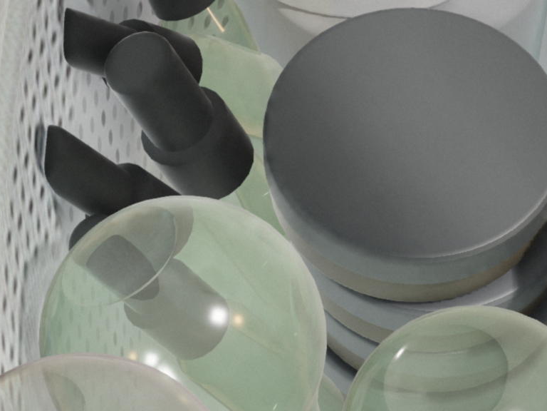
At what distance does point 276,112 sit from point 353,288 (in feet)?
0.163

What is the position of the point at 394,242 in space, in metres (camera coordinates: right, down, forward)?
(0.030, 0.009, 0.508)

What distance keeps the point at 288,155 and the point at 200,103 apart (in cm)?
2.8

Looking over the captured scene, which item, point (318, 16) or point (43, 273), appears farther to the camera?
point (318, 16)

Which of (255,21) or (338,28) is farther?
(255,21)

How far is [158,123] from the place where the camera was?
1.720ft

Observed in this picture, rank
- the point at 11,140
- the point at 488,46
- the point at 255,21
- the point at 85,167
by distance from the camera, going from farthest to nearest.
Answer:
the point at 255,21 → the point at 488,46 → the point at 85,167 → the point at 11,140

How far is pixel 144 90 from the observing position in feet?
1.681

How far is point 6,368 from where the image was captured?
17.72 inches

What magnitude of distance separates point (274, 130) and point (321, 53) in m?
0.027

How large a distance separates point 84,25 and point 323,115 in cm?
6.6

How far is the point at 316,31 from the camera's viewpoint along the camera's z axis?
1.854ft

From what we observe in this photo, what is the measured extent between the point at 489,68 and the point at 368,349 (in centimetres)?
8.4

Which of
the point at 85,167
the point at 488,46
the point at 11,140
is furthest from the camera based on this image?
the point at 488,46

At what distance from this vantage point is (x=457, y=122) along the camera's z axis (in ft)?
1.725

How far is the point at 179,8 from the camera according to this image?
56.3 cm

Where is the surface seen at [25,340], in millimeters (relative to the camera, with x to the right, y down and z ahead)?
(-57, 31, 470)

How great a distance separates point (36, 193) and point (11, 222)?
2.4 cm

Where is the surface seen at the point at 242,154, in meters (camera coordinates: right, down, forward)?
(-0.008, -0.014, 0.547)

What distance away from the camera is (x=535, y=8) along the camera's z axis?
0.579 metres

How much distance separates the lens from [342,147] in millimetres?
522

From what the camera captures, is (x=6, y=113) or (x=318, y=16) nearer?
(x=6, y=113)

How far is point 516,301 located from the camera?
533 mm
